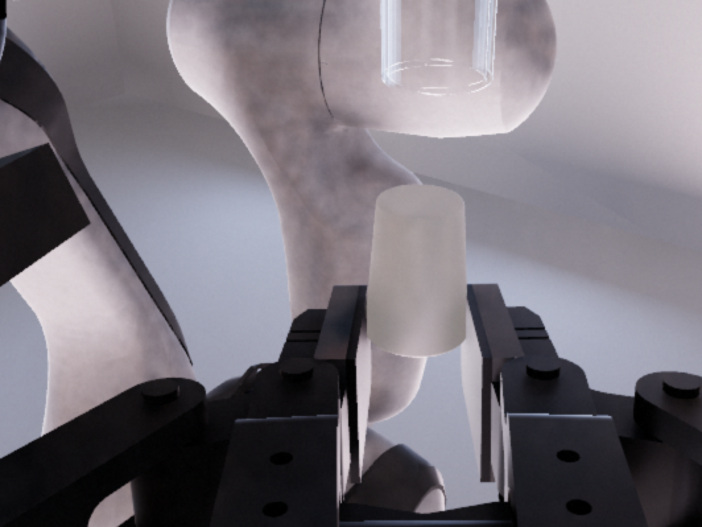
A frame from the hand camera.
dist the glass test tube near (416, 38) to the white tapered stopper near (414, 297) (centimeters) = 4.5
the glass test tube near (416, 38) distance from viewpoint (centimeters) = 12.0
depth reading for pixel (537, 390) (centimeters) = 11.0
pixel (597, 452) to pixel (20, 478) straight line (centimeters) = 6.5
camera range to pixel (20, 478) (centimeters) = 9.5
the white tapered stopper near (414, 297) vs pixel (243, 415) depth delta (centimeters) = 2.4
